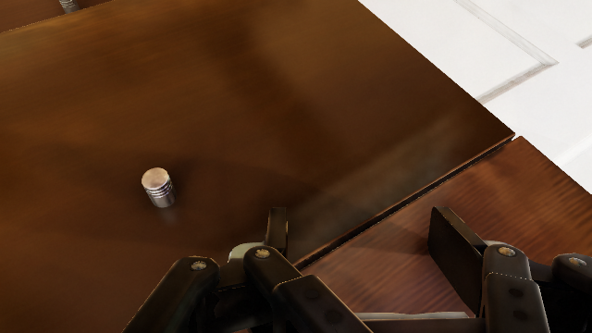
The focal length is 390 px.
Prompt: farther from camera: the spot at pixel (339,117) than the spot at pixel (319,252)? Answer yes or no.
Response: yes

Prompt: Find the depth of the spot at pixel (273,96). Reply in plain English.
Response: Roughly 21.8 cm.

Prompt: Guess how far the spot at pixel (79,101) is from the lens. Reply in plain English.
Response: About 21.2 cm from the camera.

